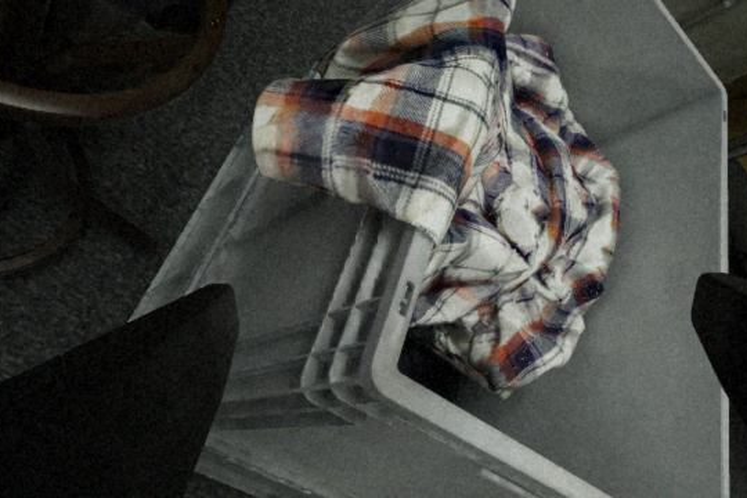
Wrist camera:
Can you tell which is nearer the fingertips, the surface at [370, 49] or the surface at [367, 317]?

The surface at [367, 317].

Quick one: gripper-relative move to the surface at [364, 432], all three components?

Left 43 millimeters, down 245 millimeters, forward 244 millimeters.

Does reaching the brown coat rack at [15, 114] mean moving the hand left or right?

Left.

Please estimate how far the brown coat rack at [15, 114] lies ahead of the gripper tips along its pointing axis.

290 millimeters.

